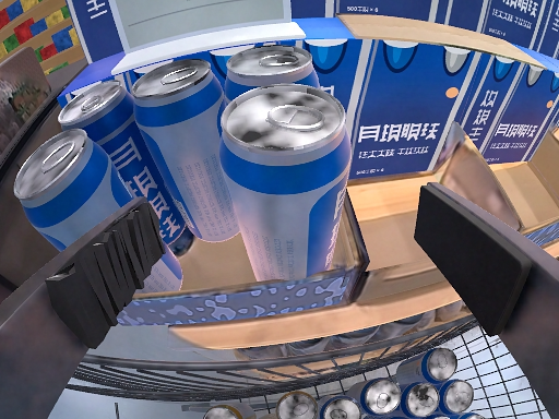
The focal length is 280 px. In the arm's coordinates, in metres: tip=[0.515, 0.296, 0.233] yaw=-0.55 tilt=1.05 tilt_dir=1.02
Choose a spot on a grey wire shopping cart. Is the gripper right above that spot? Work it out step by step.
Grey wire shopping cart: at (249, 363)
Where the gripper would land: (294, 334)
Offset right in the image ≈ -0.035 m
Offset up in the image ≈ -0.025 m
Image right, in the arm's axes = (cos(yaw), sin(yaw)) = (cos(-0.55), sin(-0.55)) = (0.853, -0.523)
Image up, in the arm's axes = (-sin(yaw), cos(yaw)) = (0.523, 0.853)
Move = offset right × image right + offset up × image up = -0.035 × (0.853, -0.523) + (-0.025) × (0.523, 0.853) = (-0.043, -0.003) m
Target = tip + move = (0.515, 0.296) + (-0.043, -0.003) = (0.472, 0.293) m
Length of the move = √((-0.043)² + (-0.003)²) = 0.043 m
Lined up (within 0.02 m)? 0.043 ≥ 0.02, so no
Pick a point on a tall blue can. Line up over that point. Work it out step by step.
Tall blue can: at (292, 156)
Where the gripper would land: (294, 334)
Offset right in the image ≈ 0.003 m
Offset up in the image ≈ 0.030 m
Image right, in the arm's axes = (cos(yaw), sin(yaw)) = (cos(-0.55), sin(-0.55)) = (0.853, -0.523)
Image up, in the arm's axes = (-sin(yaw), cos(yaw)) = (0.523, 0.853)
Move = offset right × image right + offset up × image up = 0.003 × (0.853, -0.523) + 0.030 × (0.523, 0.853) = (0.018, 0.024) m
Target = tip + move = (0.515, 0.296) + (0.018, 0.024) = (0.533, 0.320) m
Length of the move = √(0.018² + 0.024²) = 0.030 m
Already lined up (within 0.02 m)? 0.030 ≥ 0.02, so no
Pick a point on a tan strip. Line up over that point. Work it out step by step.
Tan strip: at (429, 33)
Where the gripper would land: (294, 334)
Offset right in the image ≈ 0.143 m
Offset up in the image ≈ 0.198 m
Image right, in the arm's axes = (cos(yaw), sin(yaw)) = (cos(-0.55), sin(-0.55)) = (0.853, -0.523)
Image up, in the arm's axes = (-sin(yaw), cos(yaw)) = (0.523, 0.853)
Move = offset right × image right + offset up × image up = 0.143 × (0.853, -0.523) + 0.198 × (0.523, 0.853) = (0.226, 0.094) m
Target = tip + move = (0.515, 0.296) + (0.226, 0.094) = (0.741, 0.390) m
Length of the move = √(0.226² + 0.094²) = 0.245 m
Already lined up (within 0.02 m)? 0.245 ≥ 0.02, so no
